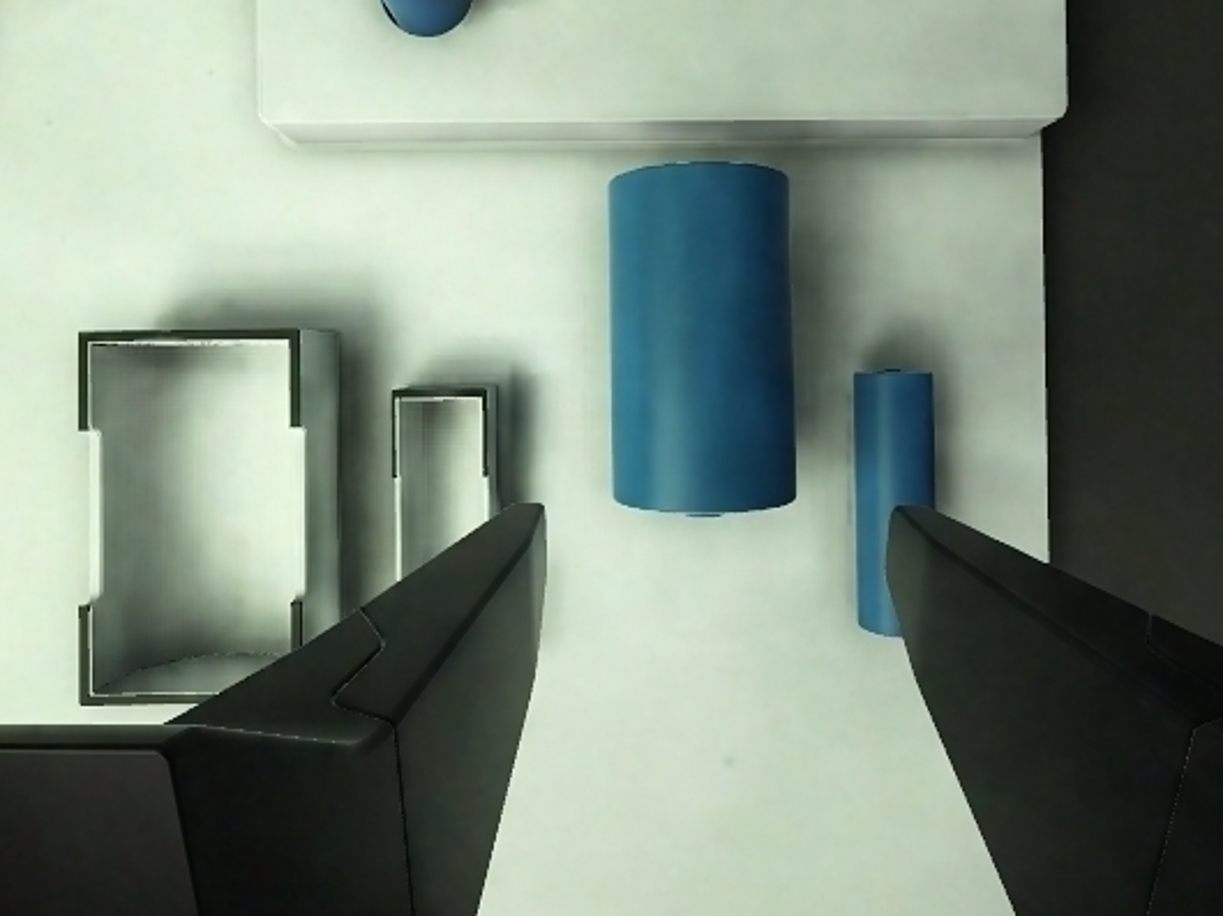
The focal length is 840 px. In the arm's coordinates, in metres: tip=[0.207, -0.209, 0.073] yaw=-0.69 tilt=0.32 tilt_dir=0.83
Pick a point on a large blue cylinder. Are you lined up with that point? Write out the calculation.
Large blue cylinder: pixel (677, 398)
Where the gripper would land: (697, 507)
Error right in the image ~ -0.003 m
Error up in the image ~ 0.018 m
Image right, in the arm's axes = (cos(yaw), sin(yaw)) = (cos(-0.69), sin(-0.69)) = (0.771, -0.637)
Image up, in the arm's axes = (-sin(yaw), cos(yaw)) = (0.637, 0.771)
Move = error right * image right + error up * image up = -0.003 * (0.771, -0.637) + 0.018 * (0.637, 0.771) = (0.009, 0.016) m
Goal = tip + move = (0.207, -0.209) + (0.009, 0.016) = (0.216, -0.193) m
Length of the move = sqrt(0.009**2 + 0.016**2) = 0.018 m
Lined up (within 0.02 m)? 0.018 < 0.02, so yes
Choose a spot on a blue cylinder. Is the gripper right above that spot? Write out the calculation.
Blue cylinder: pixel (425, 1)
Where the gripper would land: (697, 507)
Error right in the image ~ -0.046 m
Error up in the image ~ 0.084 m
Image right, in the arm's axes = (cos(yaw), sin(yaw)) = (cos(-0.69), sin(-0.69)) = (0.771, -0.637)
Image up, in the arm's axes = (-sin(yaw), cos(yaw)) = (0.637, 0.771)
Move = error right * image right + error up * image up = -0.046 * (0.771, -0.637) + 0.084 * (0.637, 0.771) = (0.018, 0.094) m
Goal = tip + move = (0.207, -0.209) + (0.018, 0.094) = (0.225, -0.115) m
Length of the move = sqrt(0.018**2 + 0.094**2) = 0.096 m
Lined up (within 0.02 m)? 0.096 >= 0.02, so no
